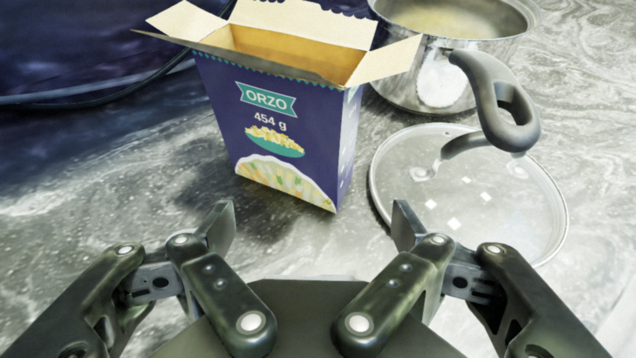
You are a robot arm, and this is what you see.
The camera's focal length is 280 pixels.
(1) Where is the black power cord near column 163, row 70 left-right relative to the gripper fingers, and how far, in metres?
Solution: 0.197 left
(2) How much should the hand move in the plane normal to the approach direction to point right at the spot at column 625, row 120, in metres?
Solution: 0.363 right, 0.020 up
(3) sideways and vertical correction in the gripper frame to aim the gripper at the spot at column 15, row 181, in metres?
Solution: 0.290 left, 0.026 down
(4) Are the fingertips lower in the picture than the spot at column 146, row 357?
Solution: no
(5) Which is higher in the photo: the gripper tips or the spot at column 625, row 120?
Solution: the spot at column 625, row 120
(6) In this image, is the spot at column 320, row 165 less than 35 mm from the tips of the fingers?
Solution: no
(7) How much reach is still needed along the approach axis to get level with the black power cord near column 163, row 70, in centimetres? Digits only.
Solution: 24.3
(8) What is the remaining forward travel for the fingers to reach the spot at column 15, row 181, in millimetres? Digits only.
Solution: 105
